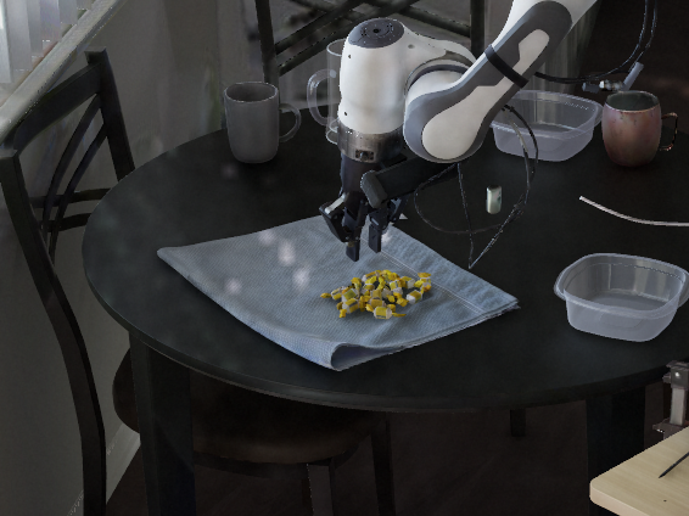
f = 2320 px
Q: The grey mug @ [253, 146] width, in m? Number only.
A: 0.12
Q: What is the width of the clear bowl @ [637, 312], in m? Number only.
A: 0.17
